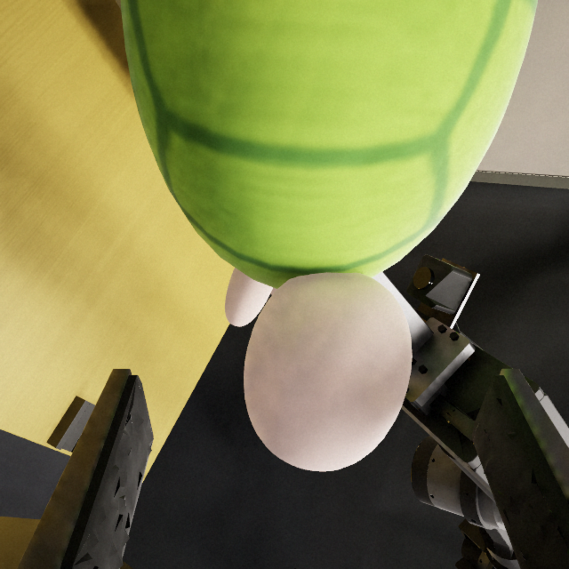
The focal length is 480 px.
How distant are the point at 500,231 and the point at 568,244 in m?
0.156

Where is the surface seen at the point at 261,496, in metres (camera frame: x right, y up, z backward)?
(-0.059, -0.552, -1.253)

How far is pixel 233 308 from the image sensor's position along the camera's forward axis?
0.175 metres

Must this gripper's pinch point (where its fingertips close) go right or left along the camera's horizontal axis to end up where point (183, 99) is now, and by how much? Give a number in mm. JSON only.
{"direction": "left", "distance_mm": 27}

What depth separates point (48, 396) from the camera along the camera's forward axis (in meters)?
0.659

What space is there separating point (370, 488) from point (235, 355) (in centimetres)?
56.1

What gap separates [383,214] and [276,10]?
0.152 feet

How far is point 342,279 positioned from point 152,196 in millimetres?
675

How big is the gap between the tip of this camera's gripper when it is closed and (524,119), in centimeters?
38.8

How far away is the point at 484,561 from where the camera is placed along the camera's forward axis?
1.899 feet

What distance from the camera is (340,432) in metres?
0.113

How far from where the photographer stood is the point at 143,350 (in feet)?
2.594

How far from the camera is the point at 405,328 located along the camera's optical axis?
0.392 feet

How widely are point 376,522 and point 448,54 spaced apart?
117.9 centimetres

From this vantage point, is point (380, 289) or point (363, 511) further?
point (363, 511)

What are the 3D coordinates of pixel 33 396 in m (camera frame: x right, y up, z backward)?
(-0.334, -0.148, -0.640)

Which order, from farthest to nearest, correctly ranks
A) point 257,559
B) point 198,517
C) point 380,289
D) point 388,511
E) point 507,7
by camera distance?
point 198,517
point 257,559
point 388,511
point 380,289
point 507,7

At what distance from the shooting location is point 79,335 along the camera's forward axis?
2.237ft

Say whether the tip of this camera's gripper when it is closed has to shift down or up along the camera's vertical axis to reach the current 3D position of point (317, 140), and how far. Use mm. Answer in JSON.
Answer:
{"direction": "up", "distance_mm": 57}

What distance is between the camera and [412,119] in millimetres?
90

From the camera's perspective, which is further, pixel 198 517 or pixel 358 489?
pixel 198 517

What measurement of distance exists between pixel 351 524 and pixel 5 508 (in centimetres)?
104.6

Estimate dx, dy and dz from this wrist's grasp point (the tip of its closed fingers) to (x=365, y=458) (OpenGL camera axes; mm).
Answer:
(190, -391, -1046)

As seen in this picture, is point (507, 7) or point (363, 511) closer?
point (507, 7)

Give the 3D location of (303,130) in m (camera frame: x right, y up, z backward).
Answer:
(0.004, 0.028, -0.088)

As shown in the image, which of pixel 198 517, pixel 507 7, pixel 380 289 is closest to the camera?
pixel 507 7

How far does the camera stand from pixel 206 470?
135.9 cm
